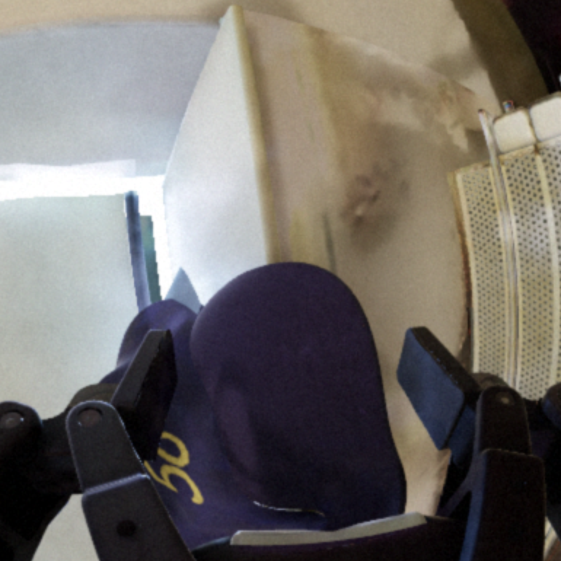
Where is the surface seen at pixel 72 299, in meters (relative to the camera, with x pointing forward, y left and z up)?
(0.422, 0.317, -0.036)

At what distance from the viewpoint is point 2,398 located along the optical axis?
348 mm

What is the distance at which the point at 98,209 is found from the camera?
0.45 metres

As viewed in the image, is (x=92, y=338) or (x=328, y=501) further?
(x=92, y=338)

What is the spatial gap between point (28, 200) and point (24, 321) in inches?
7.18

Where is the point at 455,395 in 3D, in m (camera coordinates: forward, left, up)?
(0.072, -0.045, -0.030)

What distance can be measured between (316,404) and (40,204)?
484 mm

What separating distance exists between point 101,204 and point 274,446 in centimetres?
47.5

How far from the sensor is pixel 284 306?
0.12m

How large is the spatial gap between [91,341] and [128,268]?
134mm

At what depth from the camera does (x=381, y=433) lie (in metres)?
0.10

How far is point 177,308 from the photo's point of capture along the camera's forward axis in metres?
0.22

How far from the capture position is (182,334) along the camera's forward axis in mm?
174

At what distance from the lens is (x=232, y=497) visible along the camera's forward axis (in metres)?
0.13

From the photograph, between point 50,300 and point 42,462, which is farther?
point 50,300

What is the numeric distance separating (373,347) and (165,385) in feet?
0.21

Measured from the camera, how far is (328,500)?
0.13 meters

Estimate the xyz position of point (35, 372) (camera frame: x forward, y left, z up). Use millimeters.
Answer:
(380, 368, -152)

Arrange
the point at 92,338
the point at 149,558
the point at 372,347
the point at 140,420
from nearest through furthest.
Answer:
the point at 149,558 → the point at 140,420 → the point at 372,347 → the point at 92,338

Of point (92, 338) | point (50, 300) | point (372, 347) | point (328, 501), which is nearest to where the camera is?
point (372, 347)

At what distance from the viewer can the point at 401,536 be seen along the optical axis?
0.04 m

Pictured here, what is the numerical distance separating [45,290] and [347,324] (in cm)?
47.2

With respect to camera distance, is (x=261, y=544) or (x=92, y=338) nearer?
(x=261, y=544)
